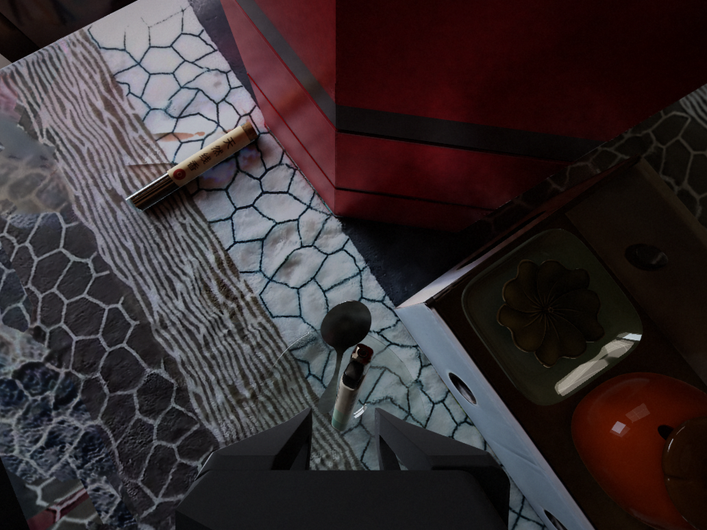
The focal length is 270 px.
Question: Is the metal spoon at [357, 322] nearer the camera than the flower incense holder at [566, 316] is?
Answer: Yes.

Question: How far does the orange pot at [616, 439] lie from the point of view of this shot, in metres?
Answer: 0.178 m.

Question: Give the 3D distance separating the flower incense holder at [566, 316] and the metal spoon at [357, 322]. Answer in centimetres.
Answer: 18.4 cm.

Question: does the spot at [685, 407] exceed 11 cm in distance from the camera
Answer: Yes.

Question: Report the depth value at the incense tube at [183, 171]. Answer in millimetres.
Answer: 216 mm.

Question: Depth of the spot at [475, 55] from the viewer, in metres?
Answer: 0.084 m.

